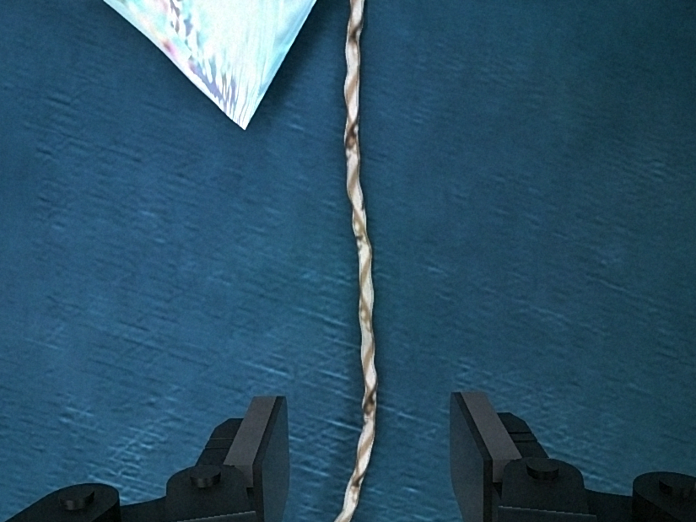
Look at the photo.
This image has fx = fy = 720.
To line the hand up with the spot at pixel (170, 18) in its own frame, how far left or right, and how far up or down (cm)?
Left 5.5 cm, then up 9.8 cm
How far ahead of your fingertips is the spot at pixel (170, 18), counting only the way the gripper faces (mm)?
67 mm
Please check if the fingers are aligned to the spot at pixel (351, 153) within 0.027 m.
No
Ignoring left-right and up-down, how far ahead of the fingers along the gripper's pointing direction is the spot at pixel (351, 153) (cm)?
9.3 cm
